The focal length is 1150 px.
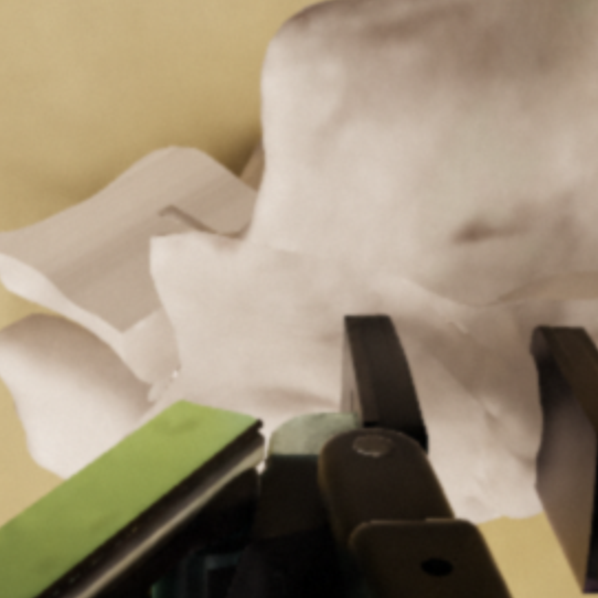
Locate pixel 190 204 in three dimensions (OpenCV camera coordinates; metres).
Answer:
(-0.027, -0.024, 0.288)

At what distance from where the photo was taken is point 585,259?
184mm

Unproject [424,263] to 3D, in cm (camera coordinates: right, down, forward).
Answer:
(1.8, -0.5, 16.7)

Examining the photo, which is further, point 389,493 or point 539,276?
point 539,276

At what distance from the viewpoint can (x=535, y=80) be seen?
0.174 m

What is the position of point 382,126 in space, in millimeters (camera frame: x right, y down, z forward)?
(12, -24, 159)

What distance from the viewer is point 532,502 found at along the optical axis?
0.169 meters

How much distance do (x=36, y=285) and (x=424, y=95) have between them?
6.08 inches

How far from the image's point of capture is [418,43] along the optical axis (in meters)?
0.159

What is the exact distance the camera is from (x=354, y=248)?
0.526 feet

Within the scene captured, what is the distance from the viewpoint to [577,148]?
182 millimetres

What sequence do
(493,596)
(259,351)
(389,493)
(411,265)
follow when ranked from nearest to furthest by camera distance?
1. (493,596)
2. (389,493)
3. (411,265)
4. (259,351)

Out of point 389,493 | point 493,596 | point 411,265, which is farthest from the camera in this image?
point 411,265

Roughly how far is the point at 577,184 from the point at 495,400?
42mm

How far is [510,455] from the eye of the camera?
166mm

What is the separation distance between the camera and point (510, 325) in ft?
0.547

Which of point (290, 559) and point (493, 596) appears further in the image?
point (290, 559)

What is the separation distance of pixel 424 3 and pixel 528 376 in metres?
0.054

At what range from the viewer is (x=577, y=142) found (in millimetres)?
181

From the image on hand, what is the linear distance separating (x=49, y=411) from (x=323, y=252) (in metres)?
0.156

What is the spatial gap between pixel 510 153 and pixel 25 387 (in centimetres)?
16.3
